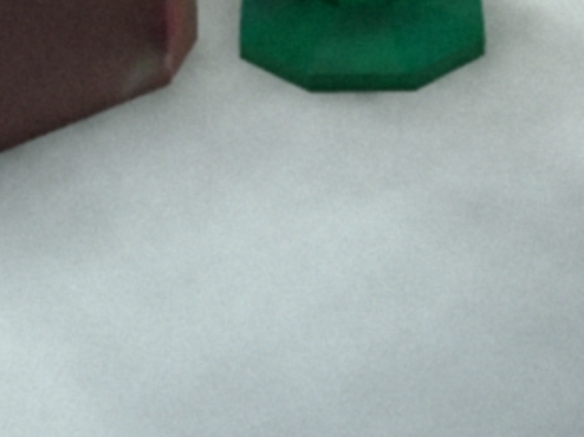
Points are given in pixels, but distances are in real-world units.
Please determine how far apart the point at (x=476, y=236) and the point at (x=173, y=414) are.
18.9 centimeters
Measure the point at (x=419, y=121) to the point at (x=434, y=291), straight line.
15.0 centimeters
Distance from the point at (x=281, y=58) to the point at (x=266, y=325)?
22.2 centimeters
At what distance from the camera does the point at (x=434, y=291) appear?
114.8 centimeters
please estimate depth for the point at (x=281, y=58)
130.9 centimeters
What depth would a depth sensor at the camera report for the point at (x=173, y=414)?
107.5 centimeters
